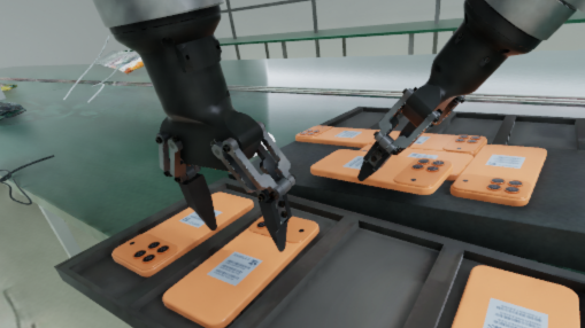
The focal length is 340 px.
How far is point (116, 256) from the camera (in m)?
0.36
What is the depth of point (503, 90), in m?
0.91
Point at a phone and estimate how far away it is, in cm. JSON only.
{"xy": [389, 178], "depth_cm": 37.4}
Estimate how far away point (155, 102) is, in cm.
126.8
